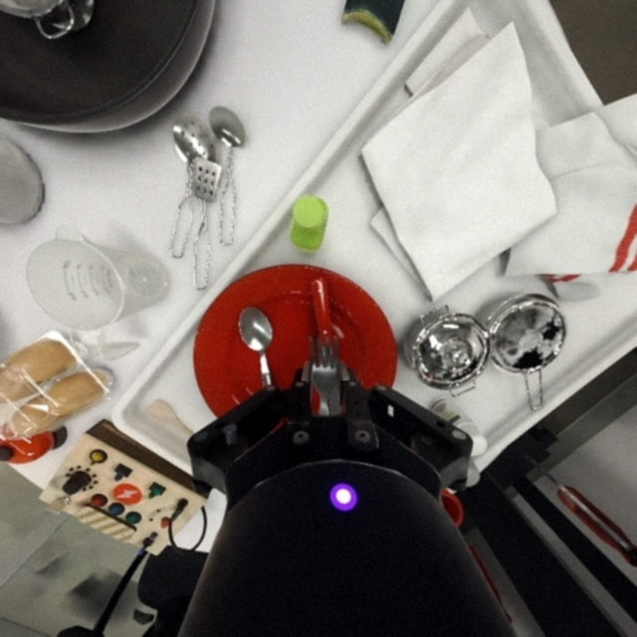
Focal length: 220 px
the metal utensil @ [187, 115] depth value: 0.218 metres.
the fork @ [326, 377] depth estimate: 0.192 metres.
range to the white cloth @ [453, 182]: 0.218 metres.
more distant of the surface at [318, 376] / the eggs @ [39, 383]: The eggs @ [39, 383].
